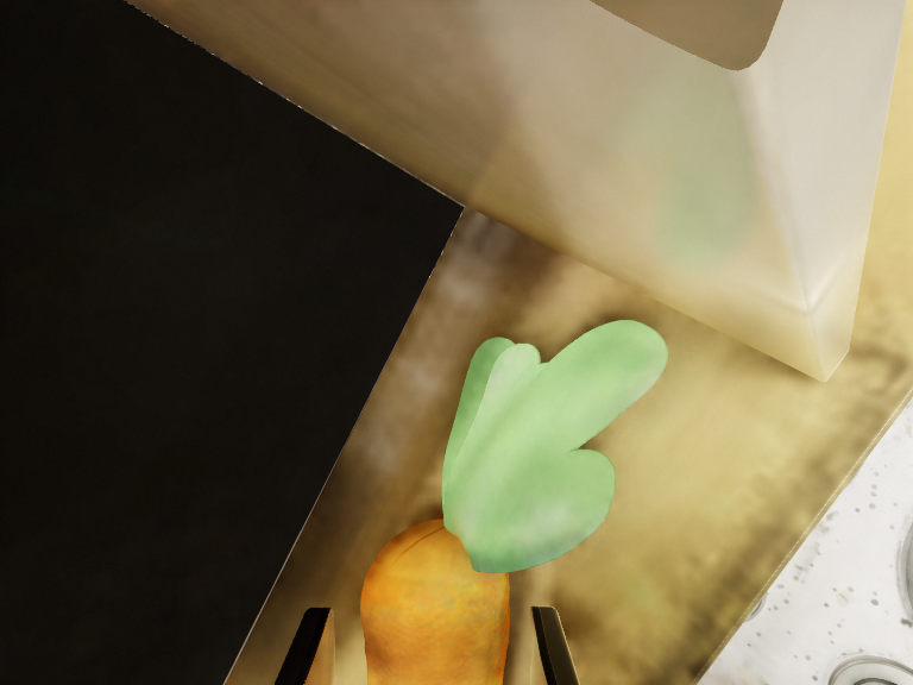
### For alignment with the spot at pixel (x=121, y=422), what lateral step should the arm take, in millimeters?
left by 83 mm

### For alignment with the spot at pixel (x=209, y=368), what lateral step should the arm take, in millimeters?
left by 64 mm

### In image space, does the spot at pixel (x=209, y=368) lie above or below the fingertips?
above

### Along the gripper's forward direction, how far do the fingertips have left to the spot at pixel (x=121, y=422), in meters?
about 0.009 m

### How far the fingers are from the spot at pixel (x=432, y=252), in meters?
about 0.119 m

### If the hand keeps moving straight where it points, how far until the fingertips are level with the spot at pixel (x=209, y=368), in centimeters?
about 2.1 cm

